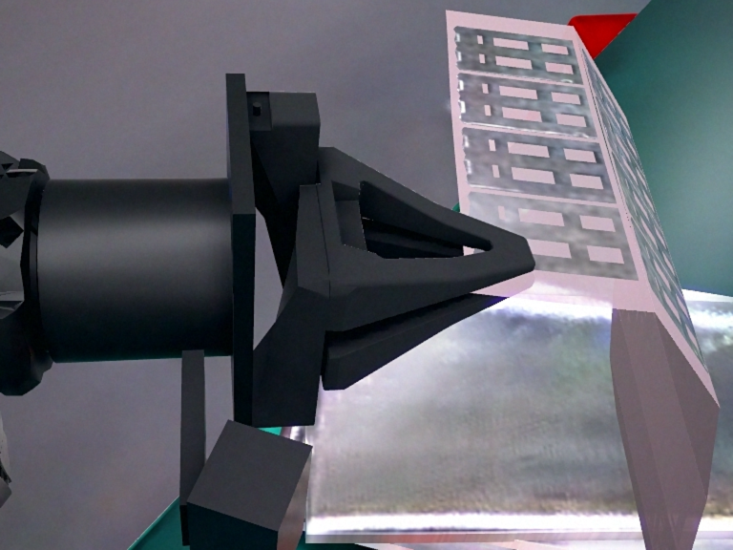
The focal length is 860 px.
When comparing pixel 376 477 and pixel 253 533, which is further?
pixel 376 477

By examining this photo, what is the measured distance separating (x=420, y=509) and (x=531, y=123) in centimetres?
29.1

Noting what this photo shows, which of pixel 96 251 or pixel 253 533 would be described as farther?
pixel 96 251

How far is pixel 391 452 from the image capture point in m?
0.58

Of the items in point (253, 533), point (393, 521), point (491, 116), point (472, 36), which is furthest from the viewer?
point (393, 521)

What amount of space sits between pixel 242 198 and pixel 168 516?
0.41 m

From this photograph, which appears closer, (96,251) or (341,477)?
(96,251)

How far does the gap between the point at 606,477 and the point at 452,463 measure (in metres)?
0.10

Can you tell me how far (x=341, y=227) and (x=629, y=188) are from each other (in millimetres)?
137

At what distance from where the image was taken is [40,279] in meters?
0.24

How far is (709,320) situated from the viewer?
69.8 centimetres

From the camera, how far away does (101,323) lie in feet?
0.81

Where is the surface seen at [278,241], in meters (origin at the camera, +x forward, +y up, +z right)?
(0.299, 0.012, -0.031)

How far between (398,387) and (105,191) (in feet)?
1.27

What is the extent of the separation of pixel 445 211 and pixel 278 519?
134mm

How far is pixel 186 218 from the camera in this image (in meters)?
0.25

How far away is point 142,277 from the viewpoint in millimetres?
245

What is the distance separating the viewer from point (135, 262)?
0.24 m

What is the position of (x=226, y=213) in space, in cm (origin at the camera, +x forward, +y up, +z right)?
(25.3, 1.8, -4.1)

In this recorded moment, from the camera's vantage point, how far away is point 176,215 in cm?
25.1

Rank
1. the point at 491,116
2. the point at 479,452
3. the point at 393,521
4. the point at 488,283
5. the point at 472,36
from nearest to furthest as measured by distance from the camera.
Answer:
the point at 488,283, the point at 491,116, the point at 472,36, the point at 393,521, the point at 479,452

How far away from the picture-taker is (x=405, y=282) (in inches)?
10.13

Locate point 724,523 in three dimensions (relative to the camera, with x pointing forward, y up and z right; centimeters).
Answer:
(56.8, -16.4, 23.6)
